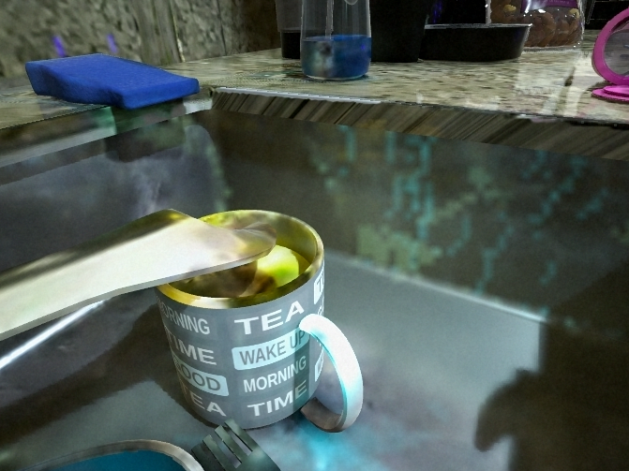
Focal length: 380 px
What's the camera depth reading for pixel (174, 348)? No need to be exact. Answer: 7 inches
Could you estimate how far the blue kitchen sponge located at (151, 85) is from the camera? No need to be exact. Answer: 10 inches
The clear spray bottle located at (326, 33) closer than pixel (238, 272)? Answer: No
